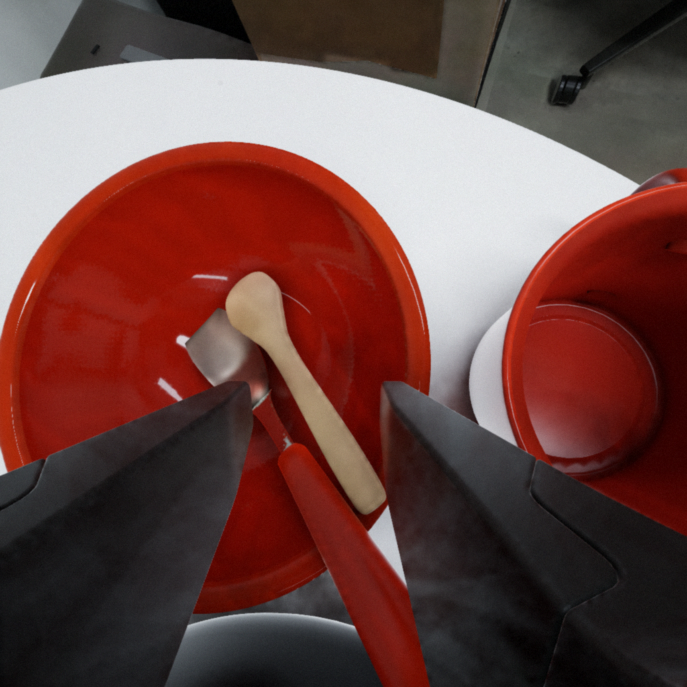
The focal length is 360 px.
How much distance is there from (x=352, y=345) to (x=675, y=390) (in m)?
0.128

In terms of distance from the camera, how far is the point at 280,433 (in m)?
0.132

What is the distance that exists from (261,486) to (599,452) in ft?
0.463

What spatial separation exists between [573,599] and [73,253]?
180 mm

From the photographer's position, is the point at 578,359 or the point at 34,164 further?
the point at 34,164

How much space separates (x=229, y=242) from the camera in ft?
0.537

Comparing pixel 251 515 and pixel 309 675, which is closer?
pixel 309 675

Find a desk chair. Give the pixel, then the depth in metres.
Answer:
(658, 21), 0.755 metres

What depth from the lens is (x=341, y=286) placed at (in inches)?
5.95

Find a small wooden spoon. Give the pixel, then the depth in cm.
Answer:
(248, 312), 16.0 cm

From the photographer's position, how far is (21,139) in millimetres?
224

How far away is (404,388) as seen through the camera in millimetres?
63

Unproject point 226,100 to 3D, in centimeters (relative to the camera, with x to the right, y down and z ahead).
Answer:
(-6.7, -13.9, 20.3)

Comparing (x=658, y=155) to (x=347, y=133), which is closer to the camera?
(x=347, y=133)

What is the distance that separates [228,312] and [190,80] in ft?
0.496

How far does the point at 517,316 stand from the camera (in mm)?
84

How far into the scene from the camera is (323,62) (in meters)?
0.403

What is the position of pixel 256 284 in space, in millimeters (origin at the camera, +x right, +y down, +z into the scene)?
(-40, -27, 165)

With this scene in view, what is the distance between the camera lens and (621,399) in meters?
0.148
